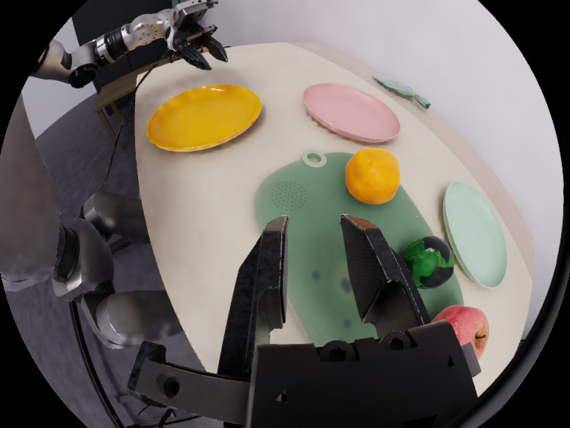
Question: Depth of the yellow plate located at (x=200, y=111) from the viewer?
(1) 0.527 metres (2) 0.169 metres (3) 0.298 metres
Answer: (3) 0.298 metres

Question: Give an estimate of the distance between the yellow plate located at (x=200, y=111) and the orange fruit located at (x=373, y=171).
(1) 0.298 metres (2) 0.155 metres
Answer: (1) 0.298 metres

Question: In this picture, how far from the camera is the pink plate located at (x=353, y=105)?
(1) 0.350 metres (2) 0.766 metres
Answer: (1) 0.350 metres

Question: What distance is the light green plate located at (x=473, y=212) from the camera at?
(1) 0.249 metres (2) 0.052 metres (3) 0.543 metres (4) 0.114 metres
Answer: (1) 0.249 metres

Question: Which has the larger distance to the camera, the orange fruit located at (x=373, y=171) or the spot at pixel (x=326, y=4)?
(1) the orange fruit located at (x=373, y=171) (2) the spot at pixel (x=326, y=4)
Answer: (2) the spot at pixel (x=326, y=4)

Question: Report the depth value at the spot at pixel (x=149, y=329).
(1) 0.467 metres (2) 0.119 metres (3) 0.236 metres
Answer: (3) 0.236 metres

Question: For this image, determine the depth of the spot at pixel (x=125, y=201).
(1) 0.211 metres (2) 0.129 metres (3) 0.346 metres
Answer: (3) 0.346 metres

